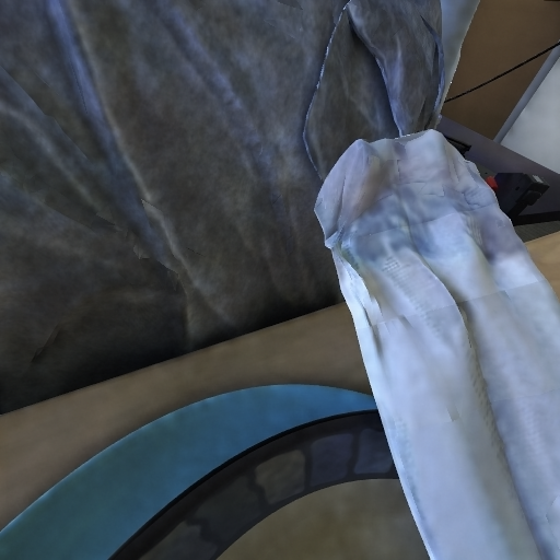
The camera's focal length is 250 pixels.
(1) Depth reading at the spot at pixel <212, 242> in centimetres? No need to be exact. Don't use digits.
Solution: fourteen centimetres
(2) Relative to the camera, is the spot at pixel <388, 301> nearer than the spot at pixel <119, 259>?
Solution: yes
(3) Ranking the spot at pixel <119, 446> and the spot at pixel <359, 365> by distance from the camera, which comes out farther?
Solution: the spot at pixel <359, 365>
